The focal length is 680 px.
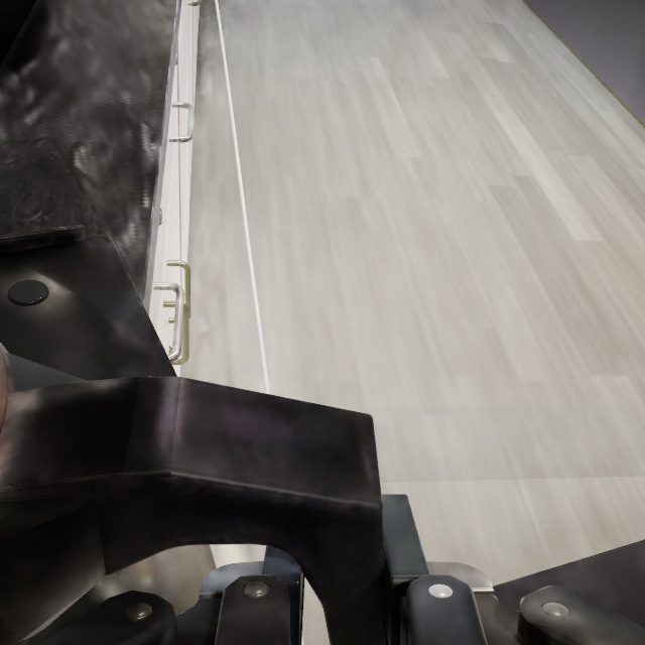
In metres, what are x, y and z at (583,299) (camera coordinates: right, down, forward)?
(0.756, -0.066, 1.977)

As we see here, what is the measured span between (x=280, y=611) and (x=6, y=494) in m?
0.048

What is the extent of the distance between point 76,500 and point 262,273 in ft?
5.841

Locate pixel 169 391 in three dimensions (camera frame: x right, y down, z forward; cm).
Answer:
(-2.7, 1.2, 12.1)

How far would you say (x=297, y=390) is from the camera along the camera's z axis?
5.179 ft

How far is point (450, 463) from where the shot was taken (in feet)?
4.857

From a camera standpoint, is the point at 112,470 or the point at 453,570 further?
the point at 453,570

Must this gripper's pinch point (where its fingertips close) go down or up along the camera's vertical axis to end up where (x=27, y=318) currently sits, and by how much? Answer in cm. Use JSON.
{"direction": "up", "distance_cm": 5.3}

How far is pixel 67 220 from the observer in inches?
20.45

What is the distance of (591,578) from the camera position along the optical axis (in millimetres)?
331

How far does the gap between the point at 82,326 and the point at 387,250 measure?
1669 millimetres

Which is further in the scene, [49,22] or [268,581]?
[49,22]

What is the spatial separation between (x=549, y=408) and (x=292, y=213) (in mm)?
967

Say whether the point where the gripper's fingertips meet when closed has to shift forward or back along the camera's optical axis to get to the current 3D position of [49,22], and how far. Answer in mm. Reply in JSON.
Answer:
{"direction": "forward", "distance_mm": 628}

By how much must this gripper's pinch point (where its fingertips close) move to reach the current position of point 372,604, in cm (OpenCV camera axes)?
(0.6, 0.8, -2.2)

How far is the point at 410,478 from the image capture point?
1.438 m

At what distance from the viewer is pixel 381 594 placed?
139mm

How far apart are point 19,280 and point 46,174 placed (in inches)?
6.26

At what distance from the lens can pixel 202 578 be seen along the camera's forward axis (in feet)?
0.552

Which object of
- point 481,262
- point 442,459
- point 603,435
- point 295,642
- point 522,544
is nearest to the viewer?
point 295,642

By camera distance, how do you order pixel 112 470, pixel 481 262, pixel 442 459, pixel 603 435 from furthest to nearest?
pixel 481 262 > pixel 603 435 > pixel 442 459 > pixel 112 470

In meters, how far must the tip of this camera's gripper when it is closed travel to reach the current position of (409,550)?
0.032

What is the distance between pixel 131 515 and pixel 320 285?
1762 millimetres

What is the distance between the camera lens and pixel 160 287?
66.8 cm

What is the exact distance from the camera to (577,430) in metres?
1.597

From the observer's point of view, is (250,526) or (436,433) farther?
(436,433)

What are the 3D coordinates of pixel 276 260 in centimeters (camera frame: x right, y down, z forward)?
(-13.0, -17.5, 192.9)
